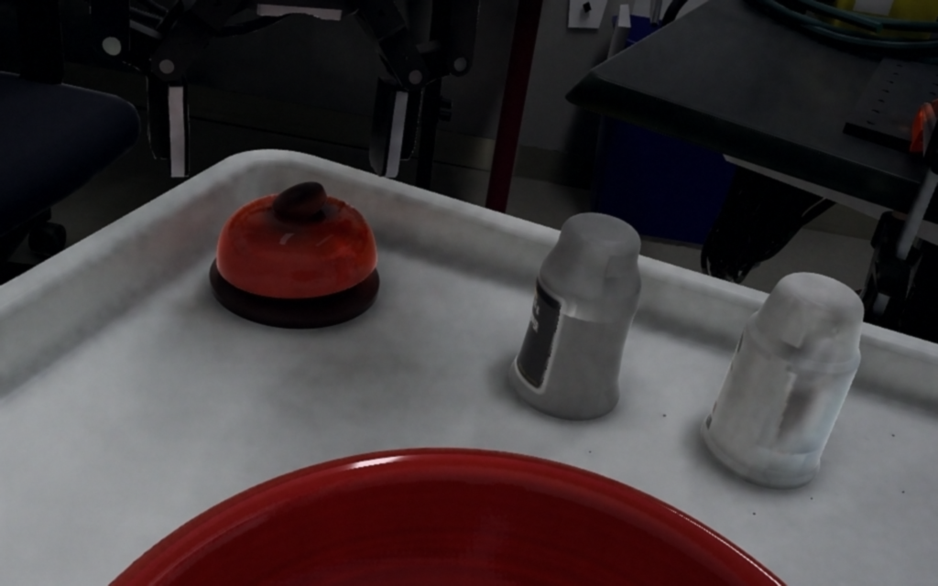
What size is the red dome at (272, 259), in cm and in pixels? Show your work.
Physical span ≈ 7.1 cm
Edges: (209, 267), (376, 247)
Span in pixels = √((376 - 209)² + (267 - 247)²) = 168 px
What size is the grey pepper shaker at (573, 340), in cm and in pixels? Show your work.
Physical span ≈ 7.7 cm
Edges: (557, 418), (600, 213)
Span in pixels = √((600 - 557)² + (418 - 213)²) = 209 px
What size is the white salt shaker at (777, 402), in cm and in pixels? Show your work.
Physical span ≈ 7.7 cm
Edges: (746, 482), (828, 277)
Span in pixels = √((828 - 746)² + (482 - 277)²) = 221 px
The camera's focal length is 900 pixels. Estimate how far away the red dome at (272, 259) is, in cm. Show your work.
Distance = focal length × physical span / span in pixels = 900 × 7.1 / 168 = 38.0 cm
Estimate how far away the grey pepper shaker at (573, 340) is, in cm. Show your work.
Distance = focal length × physical span / span in pixels = 900 × 7.7 / 209 = 33.2 cm
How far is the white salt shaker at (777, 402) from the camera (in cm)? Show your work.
Distance = focal length × physical span / span in pixels = 900 × 7.7 / 221 = 31.4 cm
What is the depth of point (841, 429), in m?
0.36
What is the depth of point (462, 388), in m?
0.34
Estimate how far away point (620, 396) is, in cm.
35.4
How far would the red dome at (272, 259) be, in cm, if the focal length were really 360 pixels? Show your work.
Distance = focal length × physical span / span in pixels = 360 × 7.1 / 168 = 15.2 cm
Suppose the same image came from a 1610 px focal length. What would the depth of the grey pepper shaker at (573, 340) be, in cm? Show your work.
Distance = focal length × physical span / span in pixels = 1610 × 7.7 / 209 = 59.3 cm
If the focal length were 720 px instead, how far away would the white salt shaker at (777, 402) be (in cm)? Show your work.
Distance = focal length × physical span / span in pixels = 720 × 7.7 / 221 = 25.1 cm
